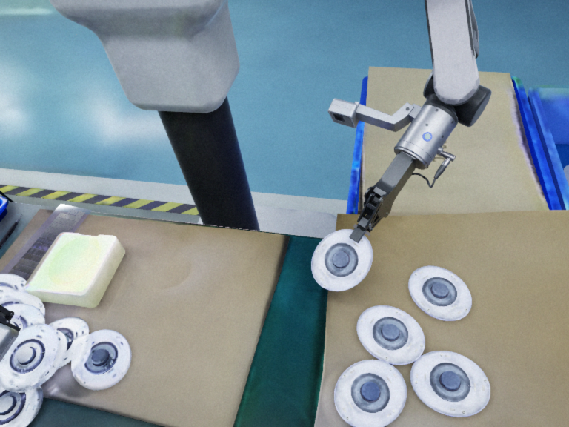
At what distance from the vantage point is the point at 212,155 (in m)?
0.792

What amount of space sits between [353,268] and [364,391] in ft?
0.541

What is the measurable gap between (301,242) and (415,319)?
230mm

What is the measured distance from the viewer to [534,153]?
89.7cm

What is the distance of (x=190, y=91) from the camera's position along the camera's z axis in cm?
65.5

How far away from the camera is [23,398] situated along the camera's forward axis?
600 mm

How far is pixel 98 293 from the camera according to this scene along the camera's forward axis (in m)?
0.692

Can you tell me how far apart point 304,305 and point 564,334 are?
0.365 metres

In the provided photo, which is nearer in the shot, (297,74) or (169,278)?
(169,278)

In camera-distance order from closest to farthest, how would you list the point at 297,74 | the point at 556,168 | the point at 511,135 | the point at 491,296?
the point at 491,296 → the point at 556,168 → the point at 511,135 → the point at 297,74

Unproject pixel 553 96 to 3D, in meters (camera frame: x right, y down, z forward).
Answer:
(0.683, -0.299, 1.063)

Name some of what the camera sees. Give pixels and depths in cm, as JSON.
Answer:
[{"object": "white disc", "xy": [343, 261], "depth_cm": 61.1}, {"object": "brown cardboard mat", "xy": [178, 288], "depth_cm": 69.9}, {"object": "pale rectangular block", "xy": [69, 261], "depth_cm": 73.6}]

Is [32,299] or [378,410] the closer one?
[378,410]

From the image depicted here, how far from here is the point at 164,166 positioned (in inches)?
79.30

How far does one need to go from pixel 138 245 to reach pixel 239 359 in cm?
30.2

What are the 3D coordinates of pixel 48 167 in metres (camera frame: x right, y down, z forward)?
(-1.187, -0.229, 2.105)

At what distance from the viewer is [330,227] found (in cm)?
131.7

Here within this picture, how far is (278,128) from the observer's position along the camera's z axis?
6.928 ft
